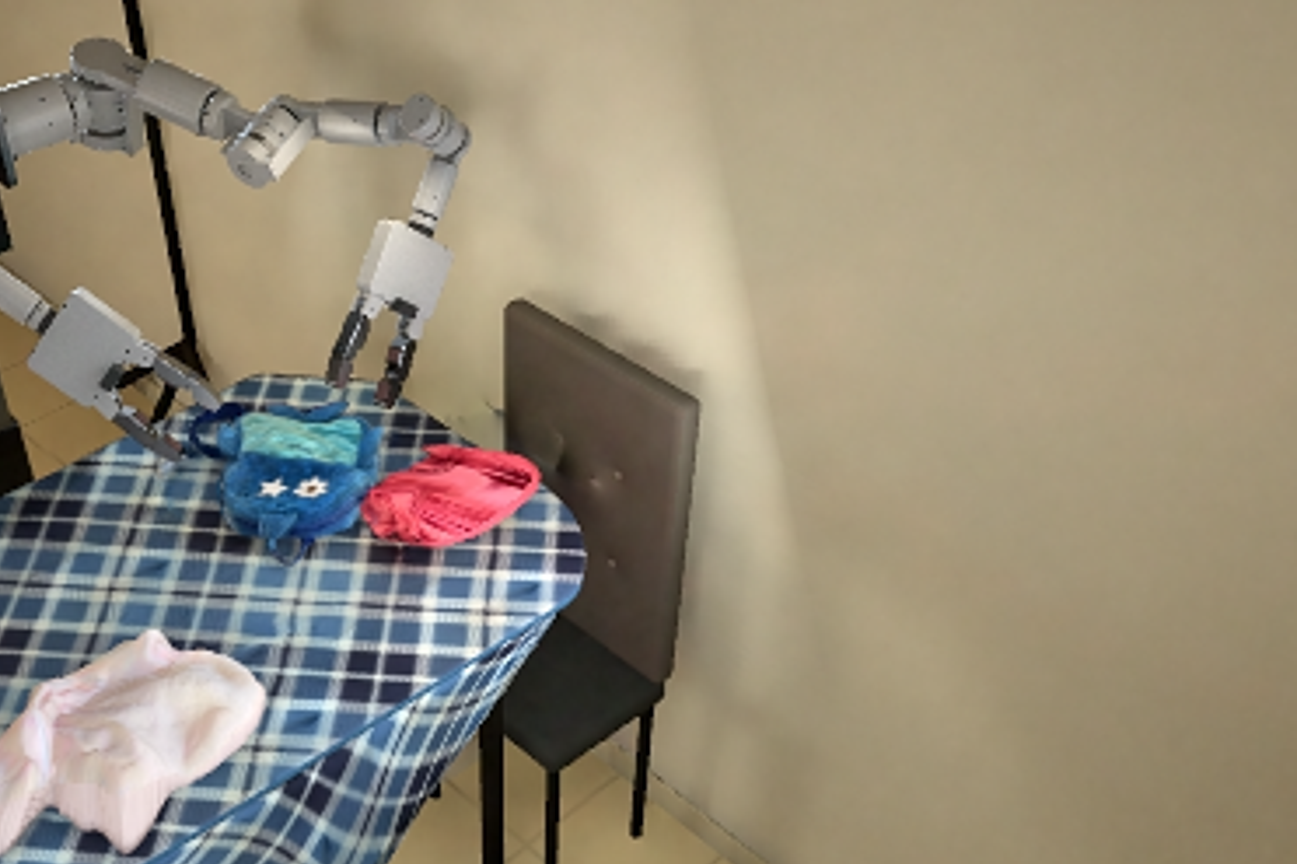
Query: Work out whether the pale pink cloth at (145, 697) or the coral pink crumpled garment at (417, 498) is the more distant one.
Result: Farther: the coral pink crumpled garment
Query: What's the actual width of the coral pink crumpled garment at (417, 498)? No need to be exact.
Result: Looks like 28 cm.
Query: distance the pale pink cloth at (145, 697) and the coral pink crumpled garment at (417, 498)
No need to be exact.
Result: Just about 58 cm.
